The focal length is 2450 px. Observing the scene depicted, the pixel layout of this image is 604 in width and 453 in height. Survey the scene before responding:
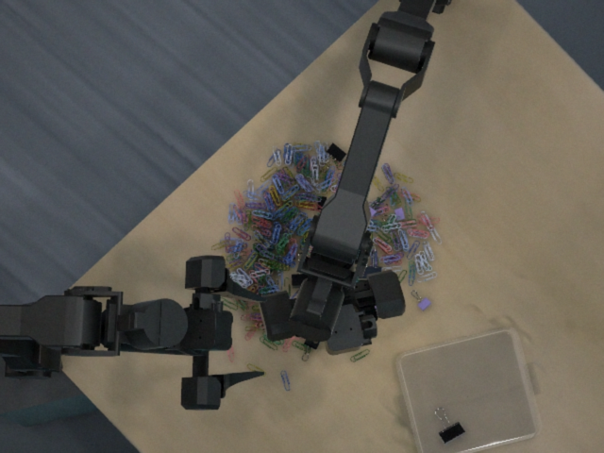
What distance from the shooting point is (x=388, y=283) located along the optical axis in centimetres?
322.2

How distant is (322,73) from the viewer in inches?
133.95

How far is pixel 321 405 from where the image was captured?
333.8 centimetres

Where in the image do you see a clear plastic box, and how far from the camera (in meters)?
(424, 375), 3.340 meters

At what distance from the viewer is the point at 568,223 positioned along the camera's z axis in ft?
11.05

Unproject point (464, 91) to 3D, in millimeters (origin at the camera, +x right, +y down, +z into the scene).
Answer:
(226, -188, 3395)

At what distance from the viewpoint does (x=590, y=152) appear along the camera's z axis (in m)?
3.38

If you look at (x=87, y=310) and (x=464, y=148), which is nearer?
(x=87, y=310)

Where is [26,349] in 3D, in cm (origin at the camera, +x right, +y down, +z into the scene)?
(-35.9, 16.1, 319.1)

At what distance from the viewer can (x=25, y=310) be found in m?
2.90

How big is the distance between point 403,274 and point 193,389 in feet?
1.65

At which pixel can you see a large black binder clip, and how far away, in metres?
[448,435], 3.316 metres

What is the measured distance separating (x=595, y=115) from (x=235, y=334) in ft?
1.91

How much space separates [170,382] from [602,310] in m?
0.60

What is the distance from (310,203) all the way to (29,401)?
0.47 meters

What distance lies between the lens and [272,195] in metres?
3.37

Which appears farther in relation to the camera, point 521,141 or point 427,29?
point 521,141

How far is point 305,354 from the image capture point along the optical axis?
10.985ft
